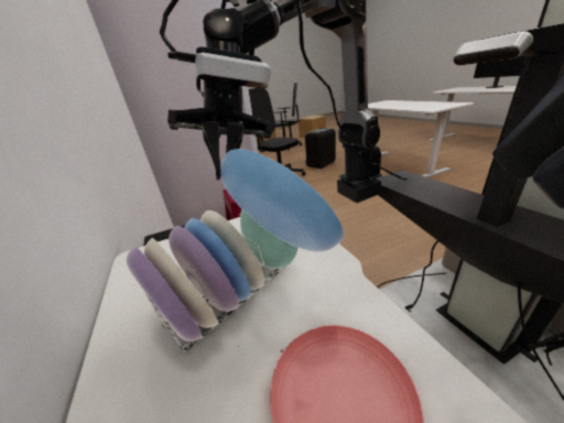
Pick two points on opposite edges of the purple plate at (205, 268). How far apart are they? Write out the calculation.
Physical size: about 17.9 cm
Edges: (172, 230), (232, 309)
Size in pixels = sqrt((232 - 172)^2 + (309 - 230)^2) = 99 px
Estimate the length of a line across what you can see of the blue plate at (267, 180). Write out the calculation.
Physical size: about 17.6 cm
Edges: (223, 158), (337, 244)
Size in pixels = sqrt((337 - 223)^2 + (244 - 158)^2) = 143 px
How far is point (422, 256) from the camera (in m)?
1.646
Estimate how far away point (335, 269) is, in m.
0.576
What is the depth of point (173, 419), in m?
0.346
